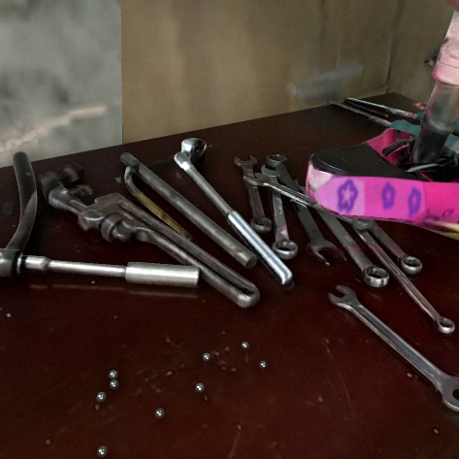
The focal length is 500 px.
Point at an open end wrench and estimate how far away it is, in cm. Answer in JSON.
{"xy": [444, 392], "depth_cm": 28.3}
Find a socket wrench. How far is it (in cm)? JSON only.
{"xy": [158, 273], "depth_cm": 33.2}
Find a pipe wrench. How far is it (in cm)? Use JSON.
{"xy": [105, 213], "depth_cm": 39.1}
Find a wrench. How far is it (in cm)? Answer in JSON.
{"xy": [301, 212], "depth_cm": 43.7}
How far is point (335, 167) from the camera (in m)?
0.31
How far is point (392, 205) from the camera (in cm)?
32.6
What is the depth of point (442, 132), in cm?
35.1
